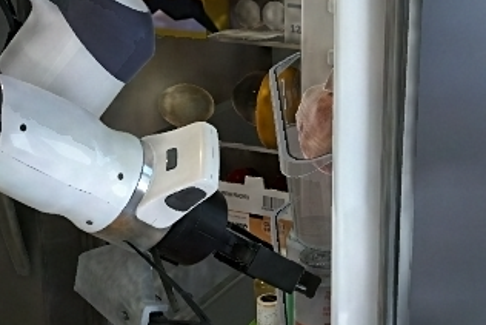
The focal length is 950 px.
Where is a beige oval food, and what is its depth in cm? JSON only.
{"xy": [199, 102], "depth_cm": 155.9}
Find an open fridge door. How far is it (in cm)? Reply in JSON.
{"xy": [472, 13], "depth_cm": 69.6}
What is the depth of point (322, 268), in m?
0.912
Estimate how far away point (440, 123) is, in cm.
71.8
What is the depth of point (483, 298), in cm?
76.7
